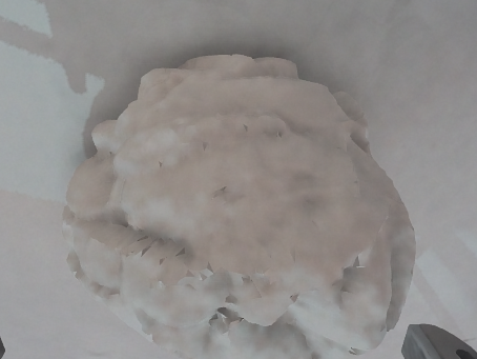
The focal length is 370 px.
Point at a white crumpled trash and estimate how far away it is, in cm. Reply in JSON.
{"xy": [212, 184], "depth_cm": 7.0}
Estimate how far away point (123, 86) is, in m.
0.127
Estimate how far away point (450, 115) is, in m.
0.154
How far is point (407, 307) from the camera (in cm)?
24.9
